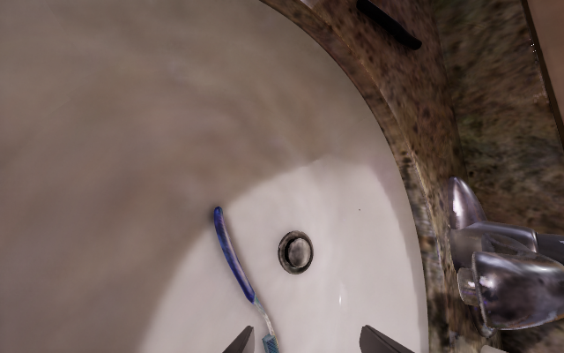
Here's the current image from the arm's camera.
<question>What's the camera's distance to the faucet located at (478, 250)? (Unit: millimetres) Format: JSON</question>
<answer>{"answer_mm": 206}</answer>
<question>distance from camera to the sink drain stopper located at (295, 251)? (Unit: millimetres) Format: JSON</question>
<answer>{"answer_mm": 299}</answer>
<question>Is point (126, 18) farther from the camera than the dark blue toothbrush located at (235, 265), or is it the other way around? Format: JSON</question>
<answer>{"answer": "dark blue toothbrush located at (235, 265)"}</answer>
<question>Of point (51, 109) and the slim black rod located at (371, 11), which lies nearer to the camera? Format: JSON</question>
<answer>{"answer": "point (51, 109)"}</answer>
<question>point (403, 90) further than 300 mm from cam
Format: JSON</question>
<answer>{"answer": false}</answer>
<question>Not the pixel distance, the real one: how far is the faucet located at (478, 250) from the slim black rod located at (371, 11)? (Unit: millimetres) Format: JSON</question>
<answer>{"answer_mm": 242}</answer>
<question>I'd like the distance from the camera to point (370, 120). (Unit: millimetres) Format: JSON</question>
<answer>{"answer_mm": 258}</answer>
